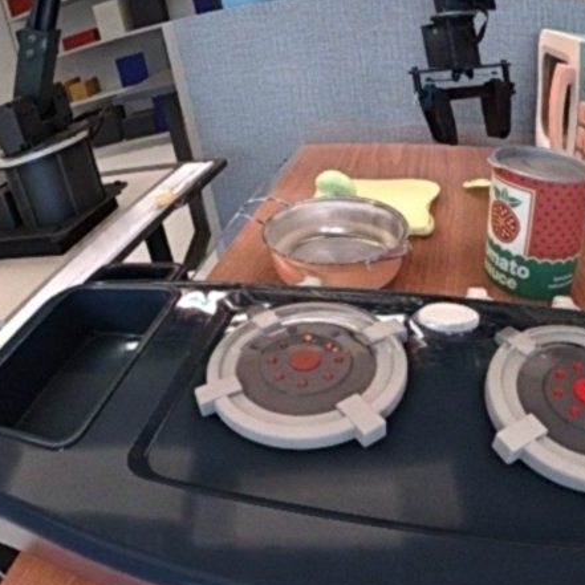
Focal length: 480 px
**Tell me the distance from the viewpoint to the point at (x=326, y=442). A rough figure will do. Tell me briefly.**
Depth: 16 cm.

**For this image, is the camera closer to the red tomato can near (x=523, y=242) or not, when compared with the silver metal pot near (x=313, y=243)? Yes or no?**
yes

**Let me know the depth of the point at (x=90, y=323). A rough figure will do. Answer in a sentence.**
I'd estimate 28 cm.

